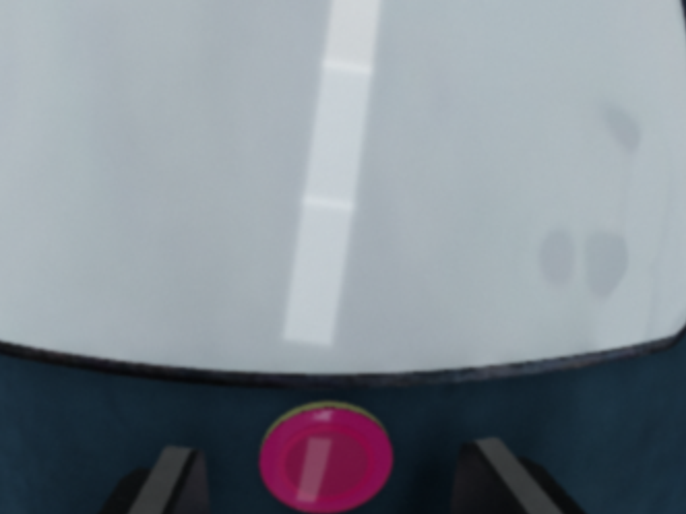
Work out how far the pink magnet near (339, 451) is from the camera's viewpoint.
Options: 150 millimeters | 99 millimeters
99 millimeters
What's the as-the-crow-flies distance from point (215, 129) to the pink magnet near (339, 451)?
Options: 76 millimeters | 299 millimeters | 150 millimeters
76 millimeters
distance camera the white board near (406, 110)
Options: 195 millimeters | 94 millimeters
94 millimeters
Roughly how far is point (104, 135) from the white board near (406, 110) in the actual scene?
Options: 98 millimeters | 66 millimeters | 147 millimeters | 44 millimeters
66 millimeters
